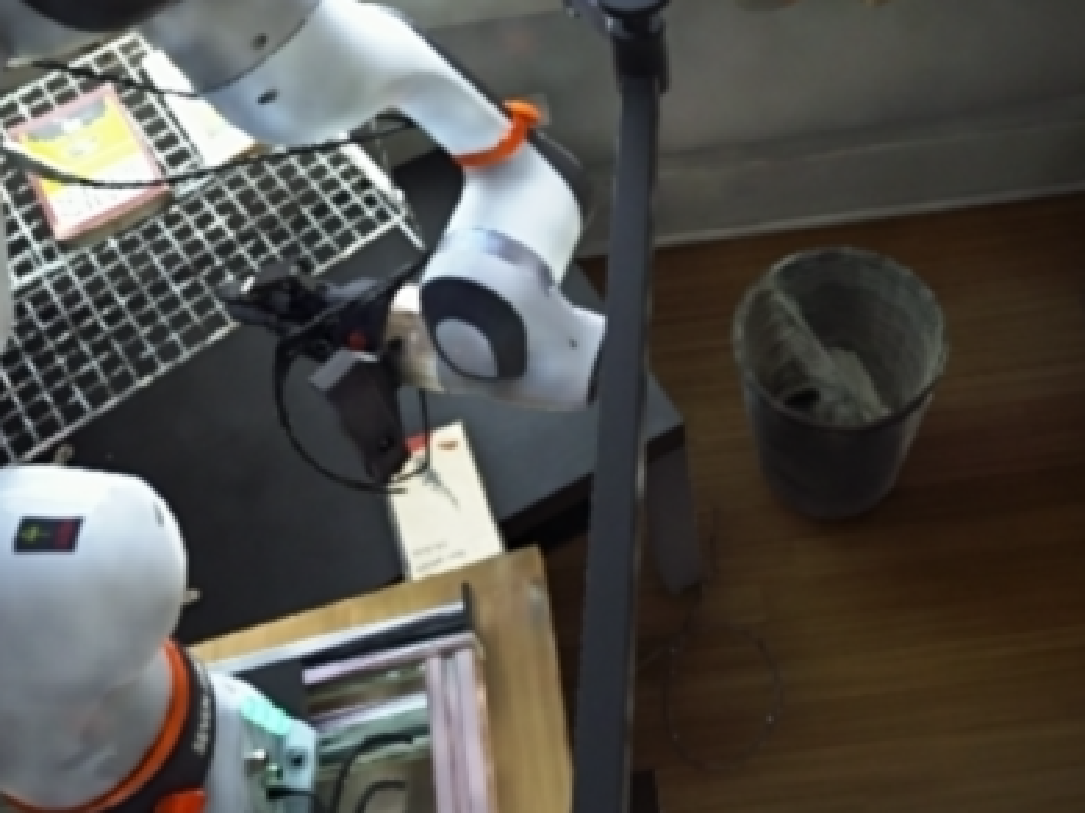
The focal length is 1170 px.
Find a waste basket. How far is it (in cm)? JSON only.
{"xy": [808, 337], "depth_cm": 171.6}
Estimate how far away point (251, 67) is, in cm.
69.3
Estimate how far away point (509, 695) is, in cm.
87.2
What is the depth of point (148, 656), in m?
0.542
